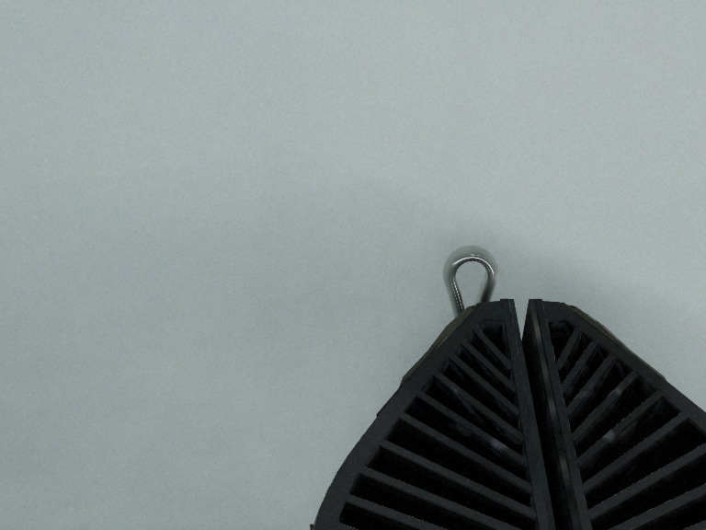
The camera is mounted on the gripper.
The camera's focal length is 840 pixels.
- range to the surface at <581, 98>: 146 mm
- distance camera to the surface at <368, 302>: 160 mm
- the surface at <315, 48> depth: 145 mm
